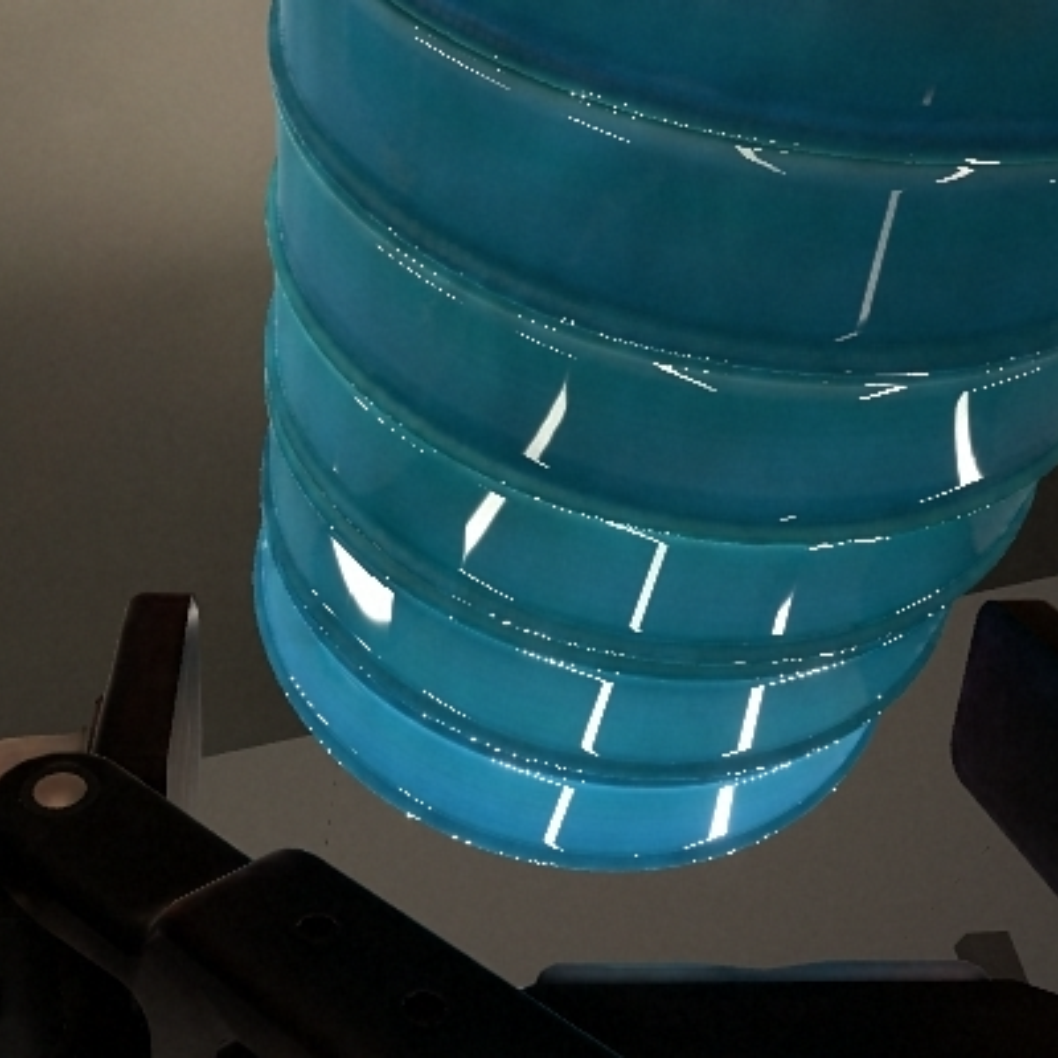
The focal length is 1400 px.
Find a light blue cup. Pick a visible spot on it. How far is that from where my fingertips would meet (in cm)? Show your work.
Where the fingertips would meet: pixel (562, 620), depth ~ 16.7 cm
Light blue cup: pixel (921, 461), depth ~ 9.6 cm
Ahead = object depth - fingertip depth = 9.6 - 16.7 = -7.1 cm
Right of the fingertips ~ 1.4 cm
Down from the fingertips ~ -1.6 cm
Distance = sqrt(ahead**2 + right**2 + down**2) = sqrt((-7.1)**2 + 1.4**2 + (-1.6)**2) = 7.4 cm
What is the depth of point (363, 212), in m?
0.096
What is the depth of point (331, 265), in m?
0.105
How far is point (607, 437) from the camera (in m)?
0.096
